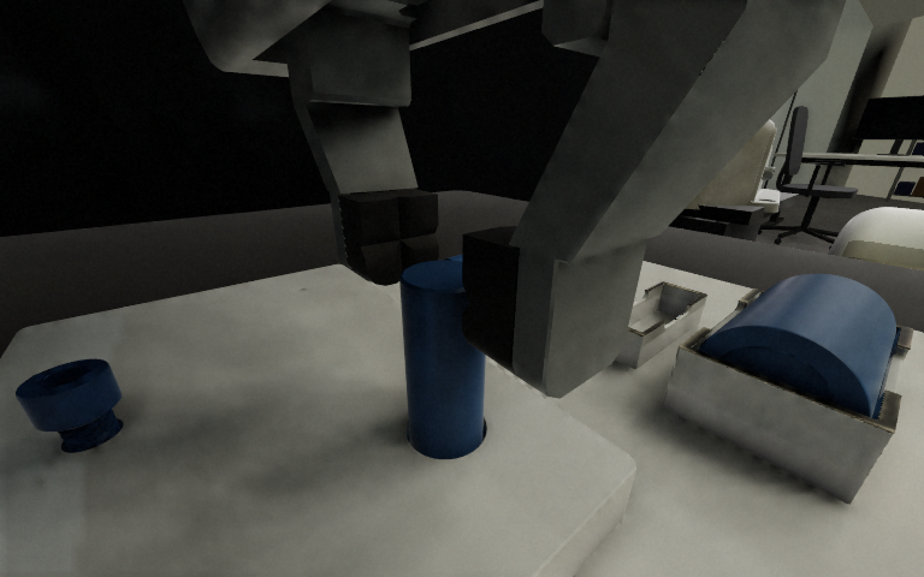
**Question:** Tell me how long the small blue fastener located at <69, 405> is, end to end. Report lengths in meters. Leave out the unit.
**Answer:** 0.018

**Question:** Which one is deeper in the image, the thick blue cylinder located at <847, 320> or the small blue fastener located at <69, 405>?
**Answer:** thick blue cylinder

